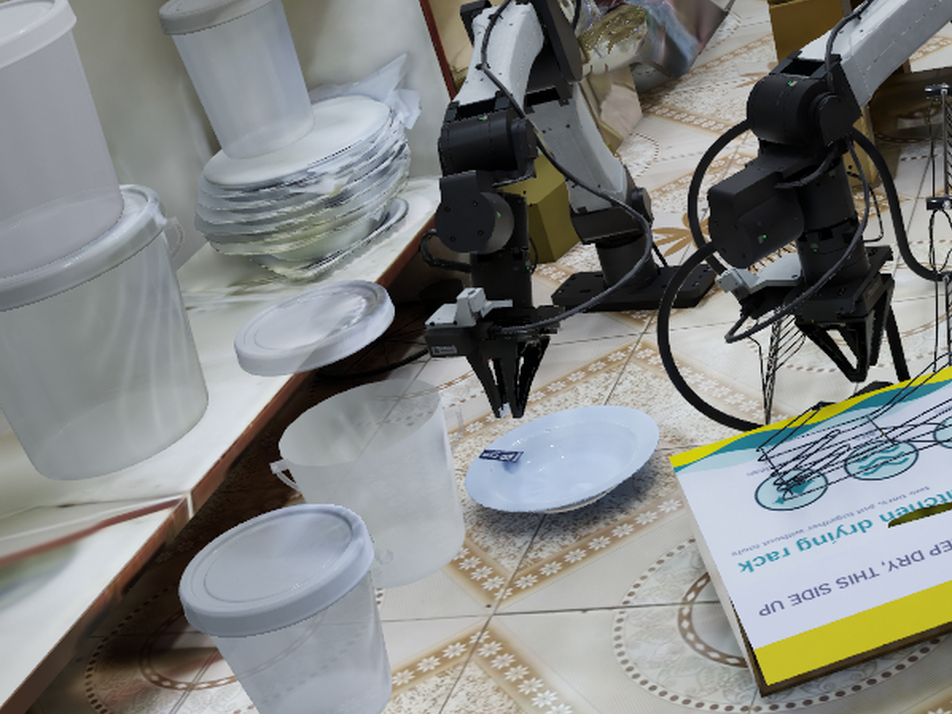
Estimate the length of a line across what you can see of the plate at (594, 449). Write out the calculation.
Physical span ≈ 19.8 cm
Opposite edges: (468, 493), (659, 429)
Span in the image = √((659 - 468)² + (493 - 429)²) = 201 px
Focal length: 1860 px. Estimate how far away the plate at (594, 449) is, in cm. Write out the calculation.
Depth = focal length · physical span / span in the image = 1860 · 19.8 / 201 = 183.2 cm
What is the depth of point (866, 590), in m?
1.390
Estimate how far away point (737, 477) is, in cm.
156.9
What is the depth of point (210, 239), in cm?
219.9
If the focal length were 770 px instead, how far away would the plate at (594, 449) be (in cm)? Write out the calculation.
Depth = focal length · physical span / span in the image = 770 · 19.8 / 201 = 75.9 cm
